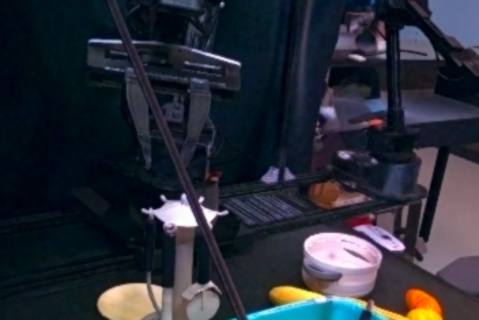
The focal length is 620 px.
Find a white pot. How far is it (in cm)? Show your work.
Position in the image: (331, 262)
Edge pixels: (303, 262), (378, 268)
Span in the image = √((378 − 303)² + (268 − 262)²) = 75 px
True span ≈ 10.8 cm
Depth = focal length × true span ÷ span in the image = 620 × 10.8 ÷ 75 = 89.3 cm
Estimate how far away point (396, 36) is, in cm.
124.7
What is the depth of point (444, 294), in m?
0.96
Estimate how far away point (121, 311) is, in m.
0.79
